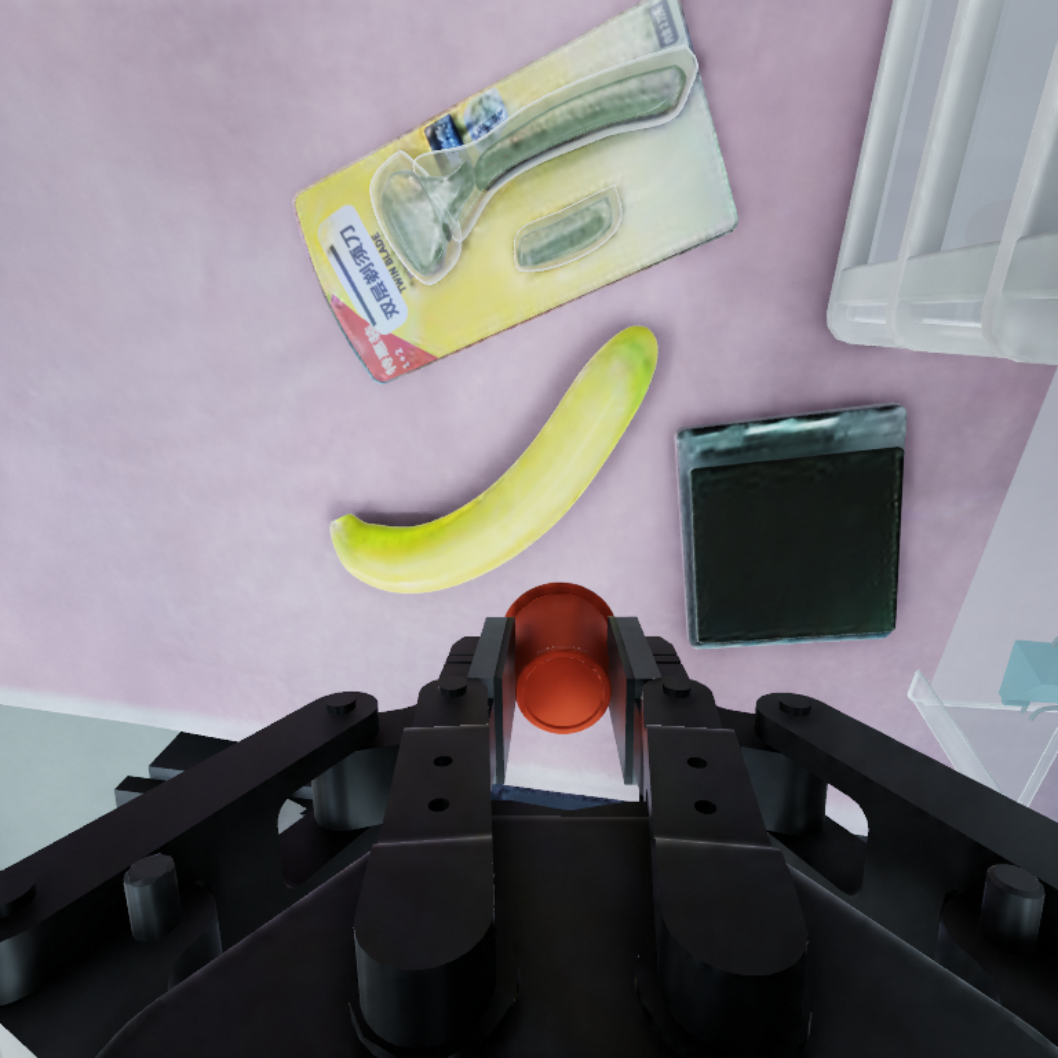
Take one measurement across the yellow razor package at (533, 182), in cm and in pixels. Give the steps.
True size ≈ 19.3 cm
Edge pixels: (315, 279), (709, 106)
Size in the image = √((709 - 315)² + (279 - 106)²) = 430 px
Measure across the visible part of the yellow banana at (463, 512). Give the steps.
True size ≈ 16.8 cm
Edge pixels: (361, 580), (645, 392)
Size in the image = √((645 - 361)² + (580 - 392)²) = 341 px
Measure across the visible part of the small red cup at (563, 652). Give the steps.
True size ≈ 3.7 cm
Edge pixels: (554, 582), (574, 732)
Size in the image = √((574 - 554)² + (732 - 582)²) = 151 px
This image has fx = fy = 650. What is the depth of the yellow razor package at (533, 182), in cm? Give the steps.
Depth = focal length × true size / size in the image = 650 × 19.3 / 430 = 29.2 cm
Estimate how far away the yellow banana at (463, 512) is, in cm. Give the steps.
Depth = focal length × true size / size in the image = 650 × 16.8 / 341 = 32.0 cm
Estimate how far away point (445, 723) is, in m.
0.10
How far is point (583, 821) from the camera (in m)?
0.08
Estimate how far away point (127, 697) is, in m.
0.41
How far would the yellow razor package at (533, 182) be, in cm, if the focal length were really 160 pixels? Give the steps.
Depth = focal length × true size / size in the image = 160 × 19.3 / 430 = 7.2 cm
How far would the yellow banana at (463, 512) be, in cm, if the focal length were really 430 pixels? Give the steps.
Depth = focal length × true size / size in the image = 430 × 16.8 / 341 = 21.2 cm
